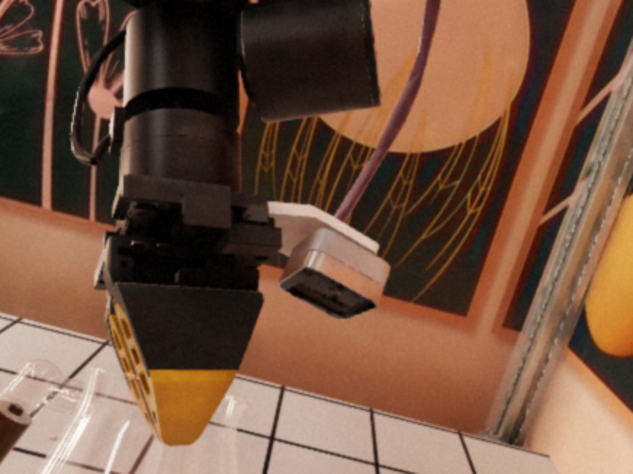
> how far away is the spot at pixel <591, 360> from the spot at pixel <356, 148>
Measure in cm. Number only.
33.6
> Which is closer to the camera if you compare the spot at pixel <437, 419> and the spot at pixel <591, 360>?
spot at pixel <591, 360>
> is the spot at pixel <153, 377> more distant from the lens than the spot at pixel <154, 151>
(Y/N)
N
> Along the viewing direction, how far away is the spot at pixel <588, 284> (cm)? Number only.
64.3
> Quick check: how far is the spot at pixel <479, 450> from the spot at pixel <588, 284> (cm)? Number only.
22.0
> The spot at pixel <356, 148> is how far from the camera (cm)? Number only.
65.1
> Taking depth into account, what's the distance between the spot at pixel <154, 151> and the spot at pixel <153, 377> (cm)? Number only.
9.8
